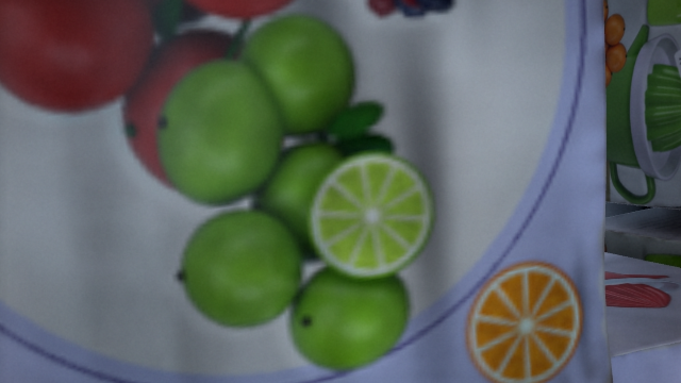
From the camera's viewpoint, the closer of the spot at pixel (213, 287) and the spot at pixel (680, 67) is the spot at pixel (213, 287).
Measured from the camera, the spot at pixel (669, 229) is 0.315 meters away.
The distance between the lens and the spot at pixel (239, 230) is 0.077 meters.
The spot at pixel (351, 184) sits 0.079 meters from the camera.
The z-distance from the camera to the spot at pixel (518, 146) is 0.083 meters.
